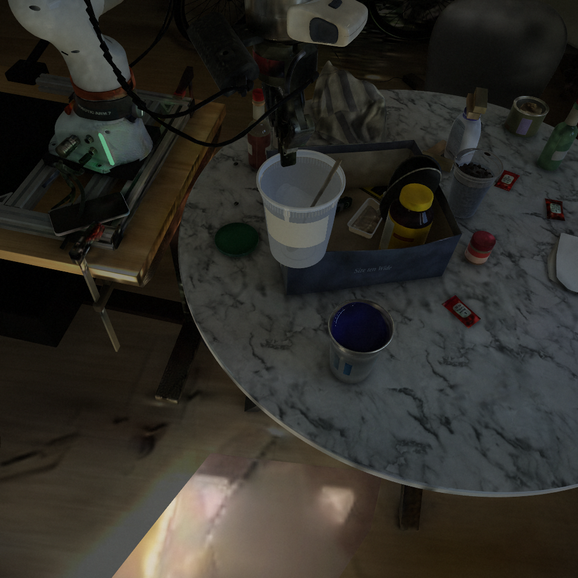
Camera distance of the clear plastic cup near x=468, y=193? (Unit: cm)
98.0
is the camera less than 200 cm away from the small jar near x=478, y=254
Yes
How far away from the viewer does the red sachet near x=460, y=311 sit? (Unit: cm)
89.0
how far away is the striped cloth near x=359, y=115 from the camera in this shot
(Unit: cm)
114.3
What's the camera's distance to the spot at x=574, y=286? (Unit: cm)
93.2
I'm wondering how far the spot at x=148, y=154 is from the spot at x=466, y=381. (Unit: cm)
82.3
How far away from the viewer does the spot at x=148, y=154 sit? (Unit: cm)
112.6
